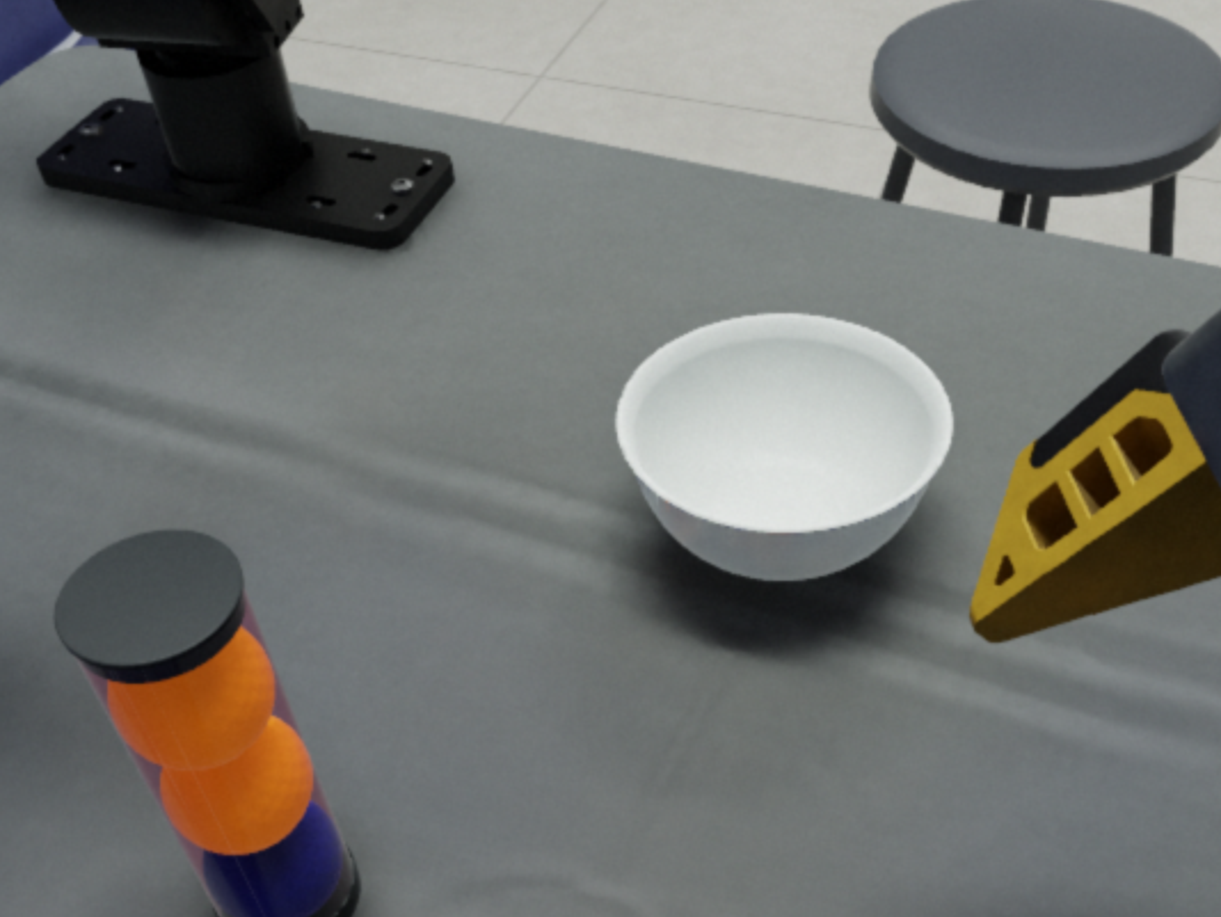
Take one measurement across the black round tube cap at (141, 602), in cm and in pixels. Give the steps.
Real size ≈ 4.2 cm
Endpoints: (57, 630), (241, 569)
Size in the image = sqrt((241 - 57)^2 + (630 - 569)^2) = 194 px
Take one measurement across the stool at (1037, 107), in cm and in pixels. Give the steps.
Real size ≈ 30.9 cm
Endpoints: (871, 75), (1216, 143)
Size in the image = sqrt((1216 - 871)^2 + (143 - 75)^2) = 352 px
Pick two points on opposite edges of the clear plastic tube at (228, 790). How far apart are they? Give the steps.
Real size ≈ 3.9 cm
Endpoints: (164, 817), (310, 757)
Size in the image = sqrt((310 - 164)^2 + (817 - 757)^2) = 158 px
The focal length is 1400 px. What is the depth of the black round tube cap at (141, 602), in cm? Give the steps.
Distance = focal length * real size / size in the image = 1400 * 4.2 / 194 = 30.3 cm
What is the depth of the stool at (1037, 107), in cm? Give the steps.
Distance = focal length * real size / size in the image = 1400 * 30.9 / 352 = 122.9 cm
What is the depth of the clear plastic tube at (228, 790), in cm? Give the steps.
Distance = focal length * real size / size in the image = 1400 * 3.9 / 158 = 34.6 cm
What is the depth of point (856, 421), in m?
0.51
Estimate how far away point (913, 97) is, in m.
1.24
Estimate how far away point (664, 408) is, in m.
0.50
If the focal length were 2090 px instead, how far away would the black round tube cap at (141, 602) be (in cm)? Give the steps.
Distance = focal length * real size / size in the image = 2090 * 4.2 / 194 = 45.2 cm
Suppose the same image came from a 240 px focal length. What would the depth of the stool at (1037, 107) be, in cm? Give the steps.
Distance = focal length * real size / size in the image = 240 * 30.9 / 352 = 21.1 cm
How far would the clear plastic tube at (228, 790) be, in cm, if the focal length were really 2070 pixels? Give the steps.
Distance = focal length * real size / size in the image = 2070 * 3.9 / 158 = 51.1 cm
